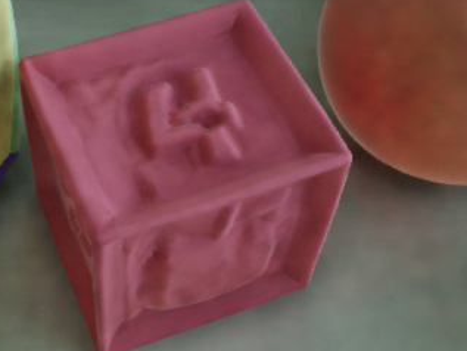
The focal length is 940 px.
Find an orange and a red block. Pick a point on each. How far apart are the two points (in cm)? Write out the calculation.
Orange: pixel (457, 86), depth ≈ 21.3 cm
Red block: pixel (170, 192), depth ≈ 19.7 cm
Difference across the image ≈ 7.0 cm
Depth difference = 21.3 - 19.7 = 1.6 cm
Distance = sqrt(difference across the image^2 + depth difference^2) = sqrt(7.0^2 + 1.6^2) = 7.2 cm
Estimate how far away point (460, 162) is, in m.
0.227
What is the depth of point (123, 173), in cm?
20.0
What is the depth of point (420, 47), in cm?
21.5
